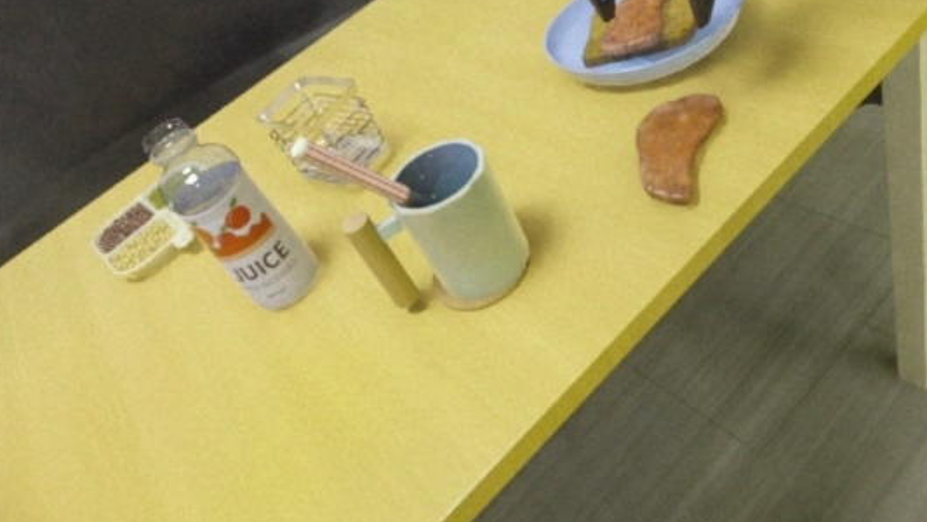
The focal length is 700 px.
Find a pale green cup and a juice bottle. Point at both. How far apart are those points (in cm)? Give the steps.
Pale green cup: pixel (466, 213), depth ≈ 50.7 cm
Juice bottle: pixel (272, 263), depth ≈ 62.6 cm
Offset in the image plane ≈ 18.4 cm
Depth offset = 62.6 - 50.7 = 11.9 cm
Distance = √(offset in the image plane² + depth offset²) = √(18.4² + 11.9²) = 21.9 cm
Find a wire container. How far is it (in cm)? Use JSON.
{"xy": [353, 143], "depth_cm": 82.7}
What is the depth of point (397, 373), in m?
0.543
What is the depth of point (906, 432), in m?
1.044
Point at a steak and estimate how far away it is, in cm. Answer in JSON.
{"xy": [698, 113], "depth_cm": 61.1}
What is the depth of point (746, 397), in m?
1.179
